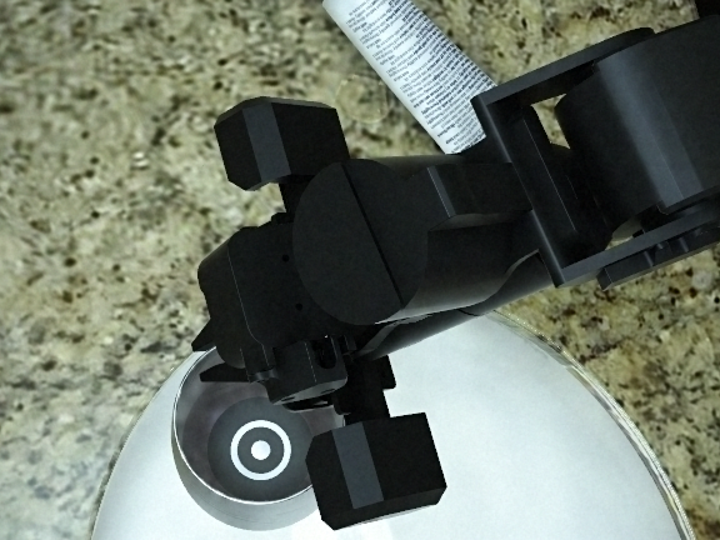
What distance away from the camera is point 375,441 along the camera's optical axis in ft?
2.015

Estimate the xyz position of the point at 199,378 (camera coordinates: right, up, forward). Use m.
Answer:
(-0.077, -0.052, 0.718)

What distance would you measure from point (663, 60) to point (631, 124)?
26 mm

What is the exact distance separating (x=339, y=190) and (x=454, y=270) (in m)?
0.048

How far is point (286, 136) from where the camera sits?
25.23 inches

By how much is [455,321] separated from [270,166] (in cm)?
10.5

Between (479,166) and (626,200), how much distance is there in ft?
0.182

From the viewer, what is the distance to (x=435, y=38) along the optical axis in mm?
877

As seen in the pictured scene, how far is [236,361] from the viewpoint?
1.920 feet

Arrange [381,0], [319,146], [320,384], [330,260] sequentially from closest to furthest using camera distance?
1. [330,260]
2. [320,384]
3. [319,146]
4. [381,0]

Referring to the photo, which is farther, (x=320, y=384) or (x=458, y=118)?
(x=458, y=118)

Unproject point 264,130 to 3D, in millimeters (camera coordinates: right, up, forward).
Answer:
(-41, 59, 638)

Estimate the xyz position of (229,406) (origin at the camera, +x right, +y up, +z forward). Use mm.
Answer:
(-68, -71, 775)

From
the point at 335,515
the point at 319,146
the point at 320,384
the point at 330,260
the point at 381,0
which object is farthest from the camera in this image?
the point at 381,0

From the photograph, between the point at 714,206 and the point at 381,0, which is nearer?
the point at 714,206

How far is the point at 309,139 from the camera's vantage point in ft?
2.139

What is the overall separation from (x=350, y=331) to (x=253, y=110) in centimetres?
11.5

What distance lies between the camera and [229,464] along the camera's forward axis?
77.0 centimetres

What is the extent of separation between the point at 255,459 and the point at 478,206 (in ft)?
1.016

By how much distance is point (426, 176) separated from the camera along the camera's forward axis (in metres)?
0.492

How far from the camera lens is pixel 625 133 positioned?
1.725ft

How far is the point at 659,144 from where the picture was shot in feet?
1.710

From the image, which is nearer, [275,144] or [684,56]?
[684,56]
